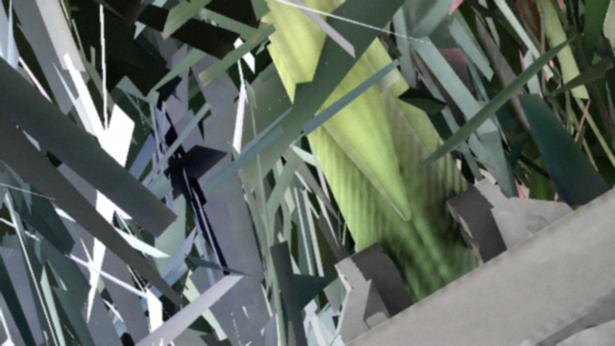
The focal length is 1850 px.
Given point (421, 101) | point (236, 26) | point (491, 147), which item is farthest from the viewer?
point (491, 147)

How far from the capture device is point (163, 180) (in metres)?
0.55

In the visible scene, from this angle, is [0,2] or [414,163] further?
[414,163]

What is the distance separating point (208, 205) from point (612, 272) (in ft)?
0.43

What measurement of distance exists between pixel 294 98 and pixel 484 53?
9.8cm

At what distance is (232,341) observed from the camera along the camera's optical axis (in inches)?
22.04

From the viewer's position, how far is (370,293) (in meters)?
0.53

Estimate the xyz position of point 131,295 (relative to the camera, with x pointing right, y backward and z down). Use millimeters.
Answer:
(-53, -555, 37)

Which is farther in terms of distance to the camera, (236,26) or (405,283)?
(405,283)

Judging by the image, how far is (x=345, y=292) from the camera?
1.914 feet

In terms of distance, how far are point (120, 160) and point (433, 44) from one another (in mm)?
122

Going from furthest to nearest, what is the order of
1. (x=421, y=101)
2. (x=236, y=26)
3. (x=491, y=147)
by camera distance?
(x=491, y=147) > (x=421, y=101) > (x=236, y=26)

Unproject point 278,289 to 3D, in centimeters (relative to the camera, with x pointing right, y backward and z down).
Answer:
(-0.9, -55.4, 3.5)

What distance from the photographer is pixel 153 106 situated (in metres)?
0.54

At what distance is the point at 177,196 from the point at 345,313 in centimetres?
6.6

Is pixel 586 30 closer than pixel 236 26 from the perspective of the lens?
No

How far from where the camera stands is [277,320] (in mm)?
570

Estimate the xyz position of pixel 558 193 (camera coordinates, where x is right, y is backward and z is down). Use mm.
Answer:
(78, -577, 6)

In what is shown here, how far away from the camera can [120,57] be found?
52.4 centimetres

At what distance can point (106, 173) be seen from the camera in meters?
0.51

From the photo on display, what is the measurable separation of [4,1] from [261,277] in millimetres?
112

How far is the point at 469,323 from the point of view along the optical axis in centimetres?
49.1
